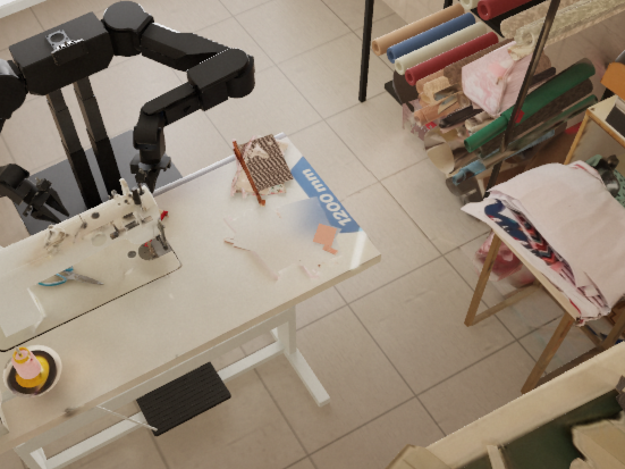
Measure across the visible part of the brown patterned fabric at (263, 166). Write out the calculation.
Actual size ≈ 12.4 cm
Edge pixels: (246, 175), (283, 157)
Size in the image = √((283 − 246)² + (175 − 157)²) = 41 px
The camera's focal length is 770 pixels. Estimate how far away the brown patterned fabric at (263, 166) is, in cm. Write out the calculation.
Distance from the camera = focal length × actual size ÷ size in the image = 770 × 12.4 ÷ 41 = 232.9 cm
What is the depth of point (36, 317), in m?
2.00
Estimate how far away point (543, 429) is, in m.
1.59
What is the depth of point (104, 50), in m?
2.18
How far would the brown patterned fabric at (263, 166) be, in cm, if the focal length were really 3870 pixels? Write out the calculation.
Distance from the camera = focal length × actual size ÷ size in the image = 3870 × 12.4 ÷ 41 = 1170.4 cm
